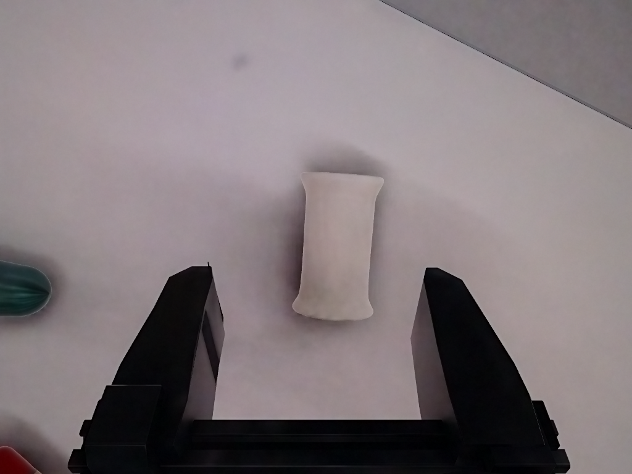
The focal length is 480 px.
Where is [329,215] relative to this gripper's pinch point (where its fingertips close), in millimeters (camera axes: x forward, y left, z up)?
(28, -4, 23)

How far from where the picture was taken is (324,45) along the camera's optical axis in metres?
0.18

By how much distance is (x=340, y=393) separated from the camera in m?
0.19

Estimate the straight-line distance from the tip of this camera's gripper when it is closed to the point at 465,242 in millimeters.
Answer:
82

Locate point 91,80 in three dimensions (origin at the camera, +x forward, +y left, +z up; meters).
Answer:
(0.182, 0.086, 0.060)

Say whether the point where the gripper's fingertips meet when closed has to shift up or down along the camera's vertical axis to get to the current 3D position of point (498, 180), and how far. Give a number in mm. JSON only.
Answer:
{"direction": "up", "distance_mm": 38}

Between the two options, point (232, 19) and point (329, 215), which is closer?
point (329, 215)

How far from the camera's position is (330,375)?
19.2cm

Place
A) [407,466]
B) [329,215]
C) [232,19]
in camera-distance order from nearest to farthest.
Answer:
[407,466]
[329,215]
[232,19]

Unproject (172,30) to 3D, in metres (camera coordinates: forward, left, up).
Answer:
(0.180, 0.054, 0.078)

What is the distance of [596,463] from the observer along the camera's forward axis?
196mm

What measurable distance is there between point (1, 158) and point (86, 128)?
0.04 metres

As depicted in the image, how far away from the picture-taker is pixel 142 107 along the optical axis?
183 millimetres

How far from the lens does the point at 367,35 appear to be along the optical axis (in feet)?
0.59

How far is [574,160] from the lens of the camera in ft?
0.61

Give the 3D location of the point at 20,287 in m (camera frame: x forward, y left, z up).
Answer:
(0.171, 0.105, -0.018)

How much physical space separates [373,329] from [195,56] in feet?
0.41

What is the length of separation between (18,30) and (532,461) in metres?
0.21

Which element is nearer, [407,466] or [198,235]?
[407,466]

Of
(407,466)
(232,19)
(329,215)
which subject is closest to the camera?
(407,466)

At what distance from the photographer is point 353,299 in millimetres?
163

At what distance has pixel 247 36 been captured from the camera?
181 millimetres

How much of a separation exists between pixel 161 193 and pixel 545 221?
151mm

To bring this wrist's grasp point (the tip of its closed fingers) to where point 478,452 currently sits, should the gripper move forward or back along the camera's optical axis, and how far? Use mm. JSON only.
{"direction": "back", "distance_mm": 42}

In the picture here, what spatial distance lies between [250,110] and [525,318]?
0.445 feet

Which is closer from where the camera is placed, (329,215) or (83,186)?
(329,215)

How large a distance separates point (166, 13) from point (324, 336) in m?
0.14
